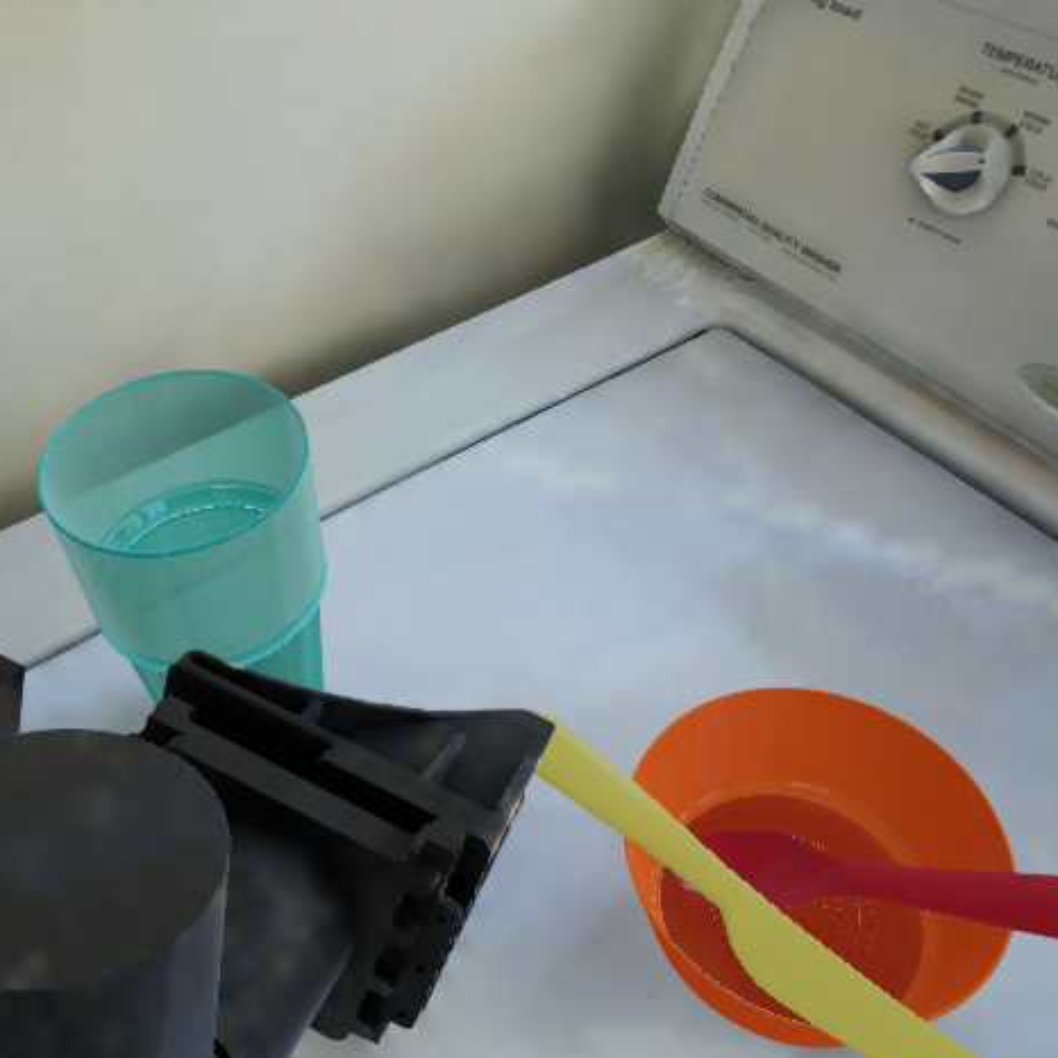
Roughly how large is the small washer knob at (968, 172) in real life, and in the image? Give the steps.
Actual size ≈ 3.7 cm
Edges: (946, 138), (989, 203)
Size in the image = √((989 − 946)² + (203 − 138)²) = 78 px
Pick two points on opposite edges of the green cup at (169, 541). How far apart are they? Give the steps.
Actual size ≈ 8.0 cm
Edges: (66, 557), (319, 520)
Size in the image = √((319 − 66)² + (557 − 520)²) = 256 px
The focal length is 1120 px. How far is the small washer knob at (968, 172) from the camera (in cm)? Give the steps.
Distance = focal length × actual size ÷ size in the image = 1120 × 3.7 ÷ 78 = 53.1 cm
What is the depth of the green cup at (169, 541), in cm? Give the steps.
Distance = focal length × actual size ÷ size in the image = 1120 × 8.0 ÷ 256 = 35.0 cm
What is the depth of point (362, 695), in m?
0.460
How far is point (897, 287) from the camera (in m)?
0.544
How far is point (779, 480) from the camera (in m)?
0.529
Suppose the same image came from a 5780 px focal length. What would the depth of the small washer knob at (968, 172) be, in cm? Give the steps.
Distance = focal length × actual size ÷ size in the image = 5780 × 3.7 ÷ 78 = 274.2 cm
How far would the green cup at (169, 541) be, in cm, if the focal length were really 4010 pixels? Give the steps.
Distance = focal length × actual size ÷ size in the image = 4010 × 8.0 ÷ 256 = 125.3 cm
